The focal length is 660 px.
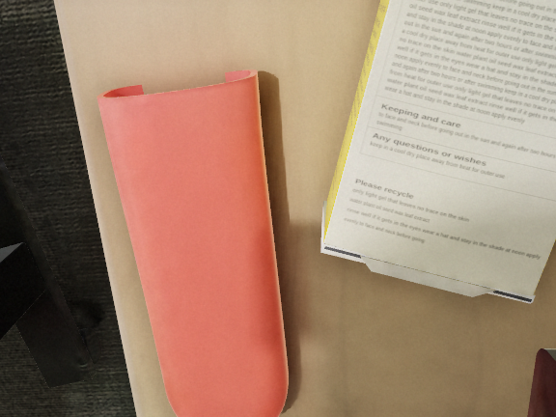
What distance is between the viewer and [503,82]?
5.55 inches

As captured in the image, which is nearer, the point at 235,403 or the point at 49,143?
the point at 235,403

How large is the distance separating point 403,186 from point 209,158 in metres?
0.048

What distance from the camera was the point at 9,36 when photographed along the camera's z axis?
94.2 cm

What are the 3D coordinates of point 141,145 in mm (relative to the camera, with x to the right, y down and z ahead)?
(-34, -16, 166)

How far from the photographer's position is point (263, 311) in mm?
182

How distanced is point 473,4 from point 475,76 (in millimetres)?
15

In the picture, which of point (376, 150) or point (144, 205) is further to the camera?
point (144, 205)

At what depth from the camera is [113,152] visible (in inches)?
6.70

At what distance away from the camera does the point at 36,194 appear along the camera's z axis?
1.020 meters

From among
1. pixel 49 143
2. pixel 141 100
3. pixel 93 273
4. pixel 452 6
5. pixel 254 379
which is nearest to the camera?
pixel 452 6

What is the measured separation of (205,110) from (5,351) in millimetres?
1091

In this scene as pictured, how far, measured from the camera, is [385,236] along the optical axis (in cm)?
15.4

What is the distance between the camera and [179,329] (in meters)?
0.185

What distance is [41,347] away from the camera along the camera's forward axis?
3.311 feet

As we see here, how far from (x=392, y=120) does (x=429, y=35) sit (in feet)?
0.062

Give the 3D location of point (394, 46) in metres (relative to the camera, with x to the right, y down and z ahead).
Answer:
(0.024, -0.034, 0.140)
